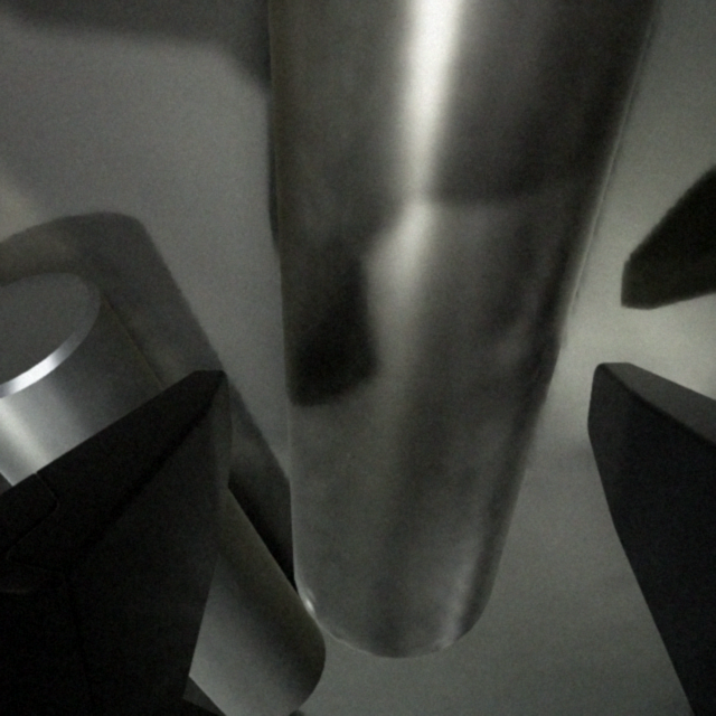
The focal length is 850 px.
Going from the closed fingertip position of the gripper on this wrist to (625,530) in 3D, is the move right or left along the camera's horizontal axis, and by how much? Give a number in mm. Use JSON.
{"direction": "right", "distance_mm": 24}

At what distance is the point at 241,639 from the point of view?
0.155 meters

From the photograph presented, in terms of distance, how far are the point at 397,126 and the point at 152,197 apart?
2.33 inches

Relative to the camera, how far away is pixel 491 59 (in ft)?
0.202

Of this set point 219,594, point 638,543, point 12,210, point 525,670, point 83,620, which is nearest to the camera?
point 83,620

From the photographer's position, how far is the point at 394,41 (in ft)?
0.203

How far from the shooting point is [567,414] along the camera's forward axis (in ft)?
0.451

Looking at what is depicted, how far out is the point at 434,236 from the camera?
7.3 cm

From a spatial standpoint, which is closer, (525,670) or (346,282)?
(346,282)

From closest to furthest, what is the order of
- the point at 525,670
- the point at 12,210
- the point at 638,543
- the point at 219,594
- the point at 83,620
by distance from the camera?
the point at 83,620 < the point at 638,543 < the point at 12,210 < the point at 219,594 < the point at 525,670

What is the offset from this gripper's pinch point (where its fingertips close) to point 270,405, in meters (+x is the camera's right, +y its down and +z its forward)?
(-0.022, 0.002, 0.034)

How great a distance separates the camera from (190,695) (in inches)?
9.37

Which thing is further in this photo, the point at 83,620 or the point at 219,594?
the point at 219,594

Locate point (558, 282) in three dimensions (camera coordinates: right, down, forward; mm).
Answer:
(20, -7, 83)

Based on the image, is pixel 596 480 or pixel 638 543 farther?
pixel 596 480

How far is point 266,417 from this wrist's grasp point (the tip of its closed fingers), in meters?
0.043

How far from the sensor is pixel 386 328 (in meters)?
0.082

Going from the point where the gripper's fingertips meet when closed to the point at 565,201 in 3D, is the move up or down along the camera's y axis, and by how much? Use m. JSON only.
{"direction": "up", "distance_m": 0.020}

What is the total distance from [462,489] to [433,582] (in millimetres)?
21

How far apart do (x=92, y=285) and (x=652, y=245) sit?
7.8 cm

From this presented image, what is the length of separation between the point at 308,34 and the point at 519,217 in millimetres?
23

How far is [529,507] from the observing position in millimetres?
157

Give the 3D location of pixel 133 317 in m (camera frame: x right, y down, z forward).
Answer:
(-0.035, -0.006, 0.134)

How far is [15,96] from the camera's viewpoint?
10.8cm

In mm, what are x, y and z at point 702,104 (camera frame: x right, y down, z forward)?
(40, -29, 98)

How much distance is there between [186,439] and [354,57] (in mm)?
41
